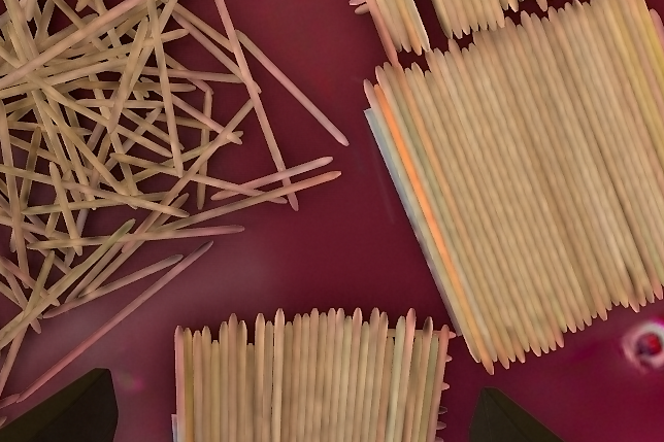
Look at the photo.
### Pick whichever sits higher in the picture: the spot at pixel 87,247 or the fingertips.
The spot at pixel 87,247

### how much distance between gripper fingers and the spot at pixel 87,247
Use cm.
5.9 cm

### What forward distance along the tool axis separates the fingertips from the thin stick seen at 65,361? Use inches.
0.5 in

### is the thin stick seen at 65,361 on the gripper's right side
Nope

